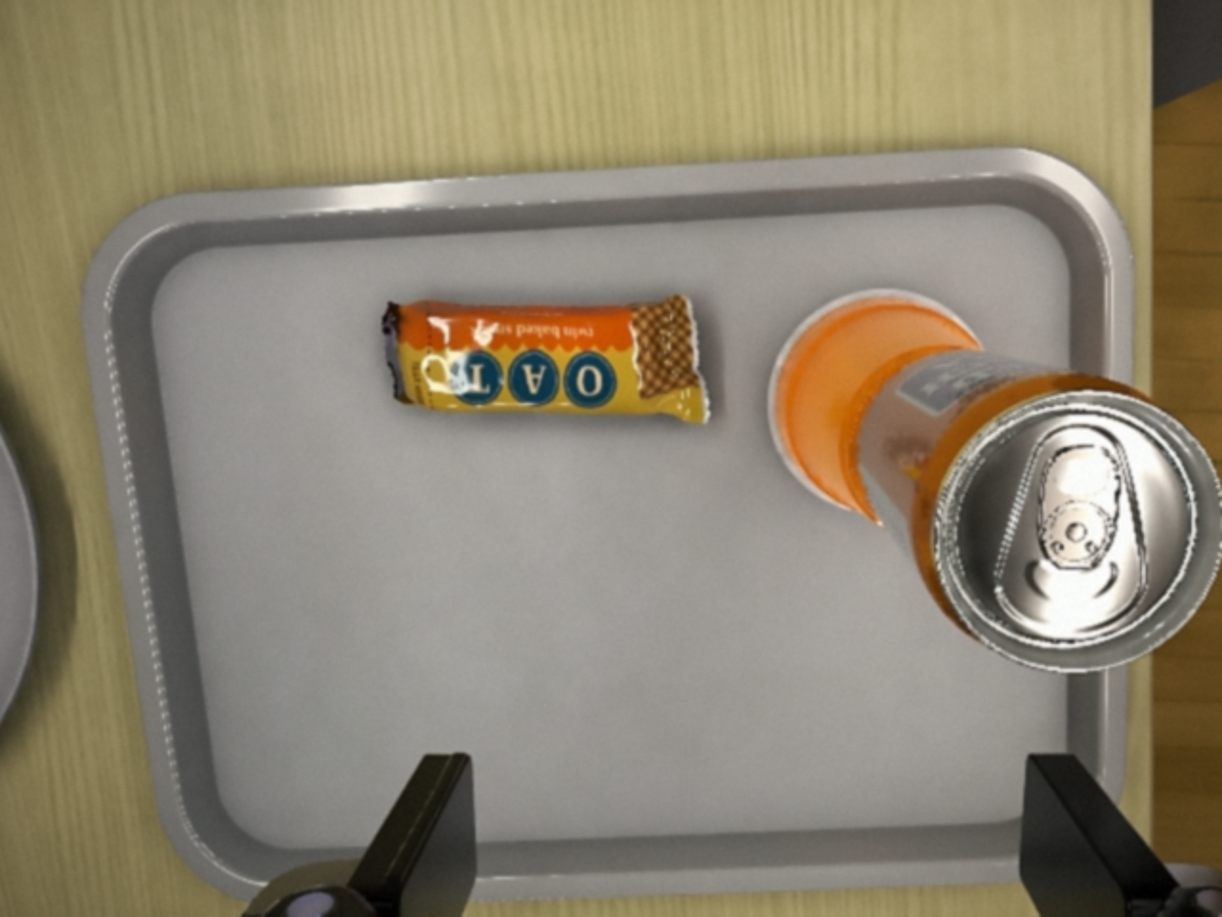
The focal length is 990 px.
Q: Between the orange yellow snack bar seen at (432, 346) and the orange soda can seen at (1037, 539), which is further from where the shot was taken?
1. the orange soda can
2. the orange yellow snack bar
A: 2. the orange yellow snack bar
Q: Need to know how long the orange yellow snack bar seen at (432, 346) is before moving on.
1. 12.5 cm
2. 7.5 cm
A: 1. 12.5 cm
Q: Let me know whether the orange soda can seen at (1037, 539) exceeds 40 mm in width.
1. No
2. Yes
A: 2. Yes
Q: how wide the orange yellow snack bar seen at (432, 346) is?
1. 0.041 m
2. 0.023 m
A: 1. 0.041 m
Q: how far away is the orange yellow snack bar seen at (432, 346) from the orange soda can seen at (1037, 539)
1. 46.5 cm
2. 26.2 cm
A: 2. 26.2 cm
